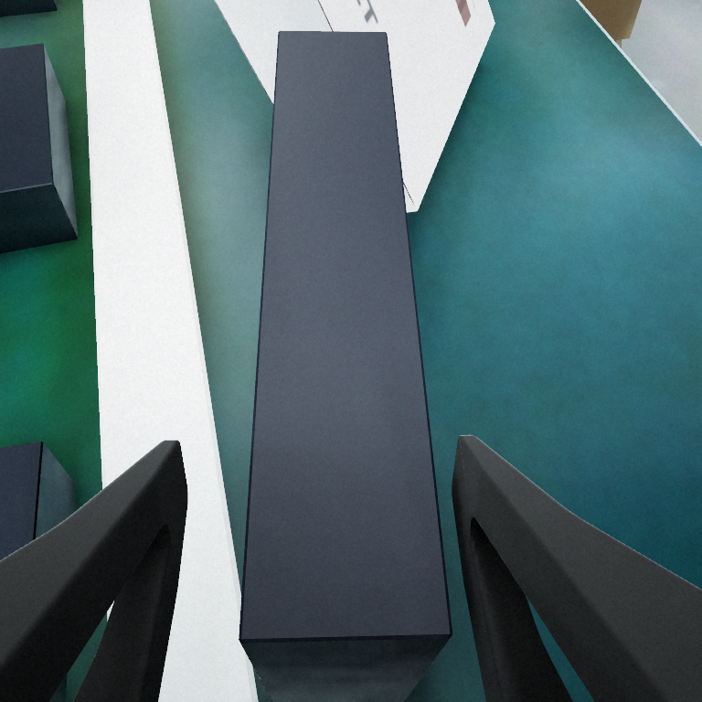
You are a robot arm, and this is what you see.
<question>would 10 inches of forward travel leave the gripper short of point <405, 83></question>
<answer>no</answer>
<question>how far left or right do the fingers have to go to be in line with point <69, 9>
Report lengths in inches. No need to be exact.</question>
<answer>left by 6 inches</answer>
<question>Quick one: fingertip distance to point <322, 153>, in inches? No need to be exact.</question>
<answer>about 3 inches</answer>
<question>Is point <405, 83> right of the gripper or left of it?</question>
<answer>right</answer>
